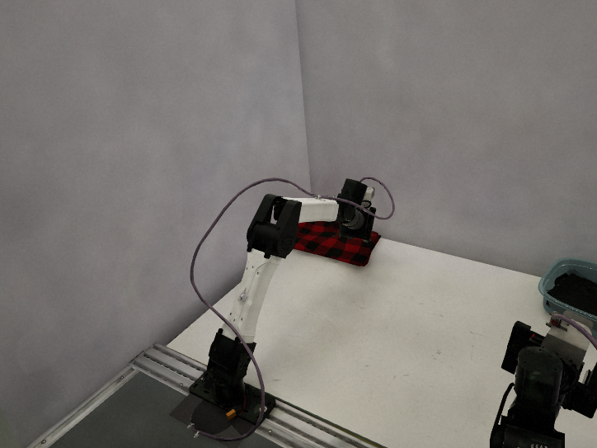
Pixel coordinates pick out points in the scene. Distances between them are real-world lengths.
distance between the point at 509,427 and the point at 359,370 ... 0.556 m
farther from viewpoint the point at 594,377 vs the point at 281,214 ... the point at 281,214
depth of the point at 383,417 ... 1.035 m
farther object (the point at 262,300 | the point at 509,427) ... the point at 262,300
the point at 281,214 / the point at 383,417 distance ... 0.480 m
point-to-point distance the point at 210,415–the point at 262,300 ... 0.264 m
the point at 359,370 depth from viewpoint ... 1.150 m
distance camera to the point at 210,415 ... 1.091 m
